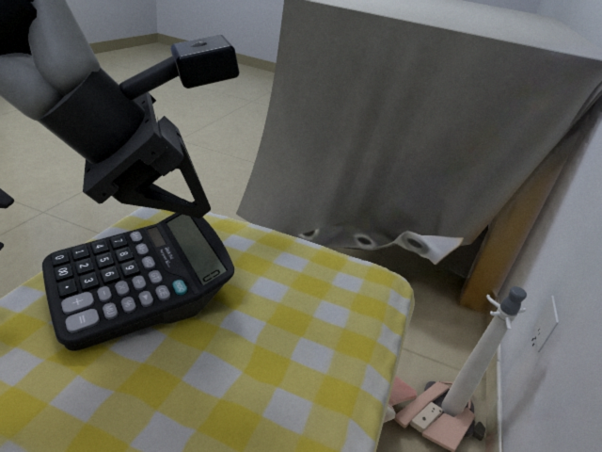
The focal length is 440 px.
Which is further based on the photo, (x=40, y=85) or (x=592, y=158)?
(x=592, y=158)

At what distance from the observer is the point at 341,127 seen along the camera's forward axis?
1.252m

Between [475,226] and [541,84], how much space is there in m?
0.388

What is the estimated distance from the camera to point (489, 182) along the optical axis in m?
1.146

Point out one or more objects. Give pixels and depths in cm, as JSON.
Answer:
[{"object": "wall socket", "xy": [552, 321], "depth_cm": 86.4}, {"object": "black calculator", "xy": [173, 254], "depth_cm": 40.7}]

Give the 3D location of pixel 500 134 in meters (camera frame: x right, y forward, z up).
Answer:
(0.506, 1.109, 0.232)

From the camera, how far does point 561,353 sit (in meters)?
0.788

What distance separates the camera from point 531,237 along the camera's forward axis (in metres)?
1.202

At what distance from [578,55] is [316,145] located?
2.176ft

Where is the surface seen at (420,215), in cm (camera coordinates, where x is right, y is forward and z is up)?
(33.8, 123.3, 3.0)

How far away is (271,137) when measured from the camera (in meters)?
1.312

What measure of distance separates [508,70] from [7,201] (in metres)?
1.053

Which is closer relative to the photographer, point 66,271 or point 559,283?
point 66,271

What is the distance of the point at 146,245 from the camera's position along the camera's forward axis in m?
0.418

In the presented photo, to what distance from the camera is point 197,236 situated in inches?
16.54

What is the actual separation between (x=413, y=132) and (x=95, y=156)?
1.003 m

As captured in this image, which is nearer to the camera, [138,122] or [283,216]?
[138,122]

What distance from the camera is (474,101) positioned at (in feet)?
3.561
